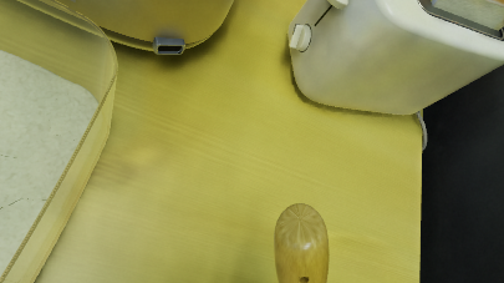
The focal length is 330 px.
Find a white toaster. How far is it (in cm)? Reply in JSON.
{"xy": [359, 54], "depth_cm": 33.2}
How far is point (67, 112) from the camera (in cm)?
25.9
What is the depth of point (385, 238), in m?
0.420
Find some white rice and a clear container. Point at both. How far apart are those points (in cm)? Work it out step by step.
White rice: pixel (10, 115), depth: about 24.0 cm
Clear container: pixel (42, 35), depth: about 22.6 cm
Gap in the image plane: about 6.3 cm
Depth gap = 24.0 - 22.6 = 1.4 cm
Straight-line distance = sqrt(gap in the image plane^2 + depth gap^2) = sqrt(6.3^2 + 1.4^2) = 6.5 cm
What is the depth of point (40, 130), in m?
0.247
